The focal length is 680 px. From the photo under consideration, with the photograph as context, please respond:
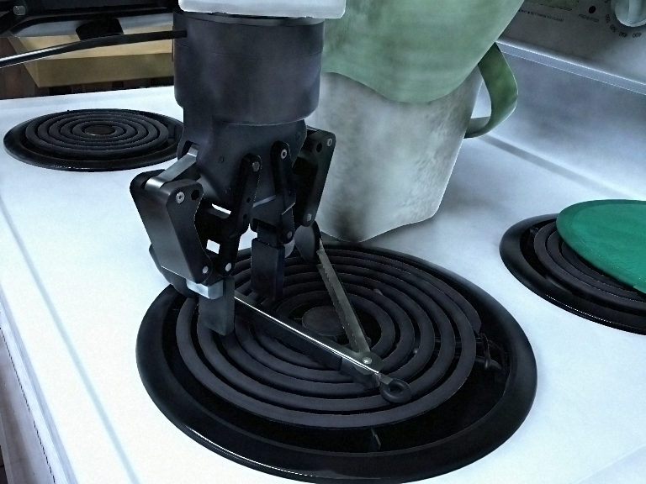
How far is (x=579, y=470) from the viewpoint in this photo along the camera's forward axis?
1.122 feet

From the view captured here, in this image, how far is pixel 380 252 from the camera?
52.2 cm

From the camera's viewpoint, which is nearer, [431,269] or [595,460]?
[595,460]

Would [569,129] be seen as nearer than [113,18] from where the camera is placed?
No

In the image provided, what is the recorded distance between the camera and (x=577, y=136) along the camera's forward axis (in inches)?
29.39

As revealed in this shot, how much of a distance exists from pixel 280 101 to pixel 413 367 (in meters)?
0.171

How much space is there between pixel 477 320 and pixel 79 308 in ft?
0.845

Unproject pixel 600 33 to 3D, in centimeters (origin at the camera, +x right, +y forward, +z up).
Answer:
(26.5, 64.7, 19.9)

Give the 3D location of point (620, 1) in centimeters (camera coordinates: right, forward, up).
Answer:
(26.6, 60.8, 21.6)

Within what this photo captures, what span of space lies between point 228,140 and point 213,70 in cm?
3.7

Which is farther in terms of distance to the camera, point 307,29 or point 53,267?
point 53,267

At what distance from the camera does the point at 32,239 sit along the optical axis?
51.6cm

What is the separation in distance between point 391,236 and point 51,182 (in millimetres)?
308

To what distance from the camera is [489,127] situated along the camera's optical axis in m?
0.531

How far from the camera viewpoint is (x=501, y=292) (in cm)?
49.3

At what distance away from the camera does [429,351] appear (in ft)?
1.329

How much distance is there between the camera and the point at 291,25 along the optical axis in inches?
12.17

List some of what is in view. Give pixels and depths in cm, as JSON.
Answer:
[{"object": "large coil stove burner", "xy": [309, 370], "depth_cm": 38.3}, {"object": "utensil", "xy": [309, 238], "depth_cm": 48.5}]
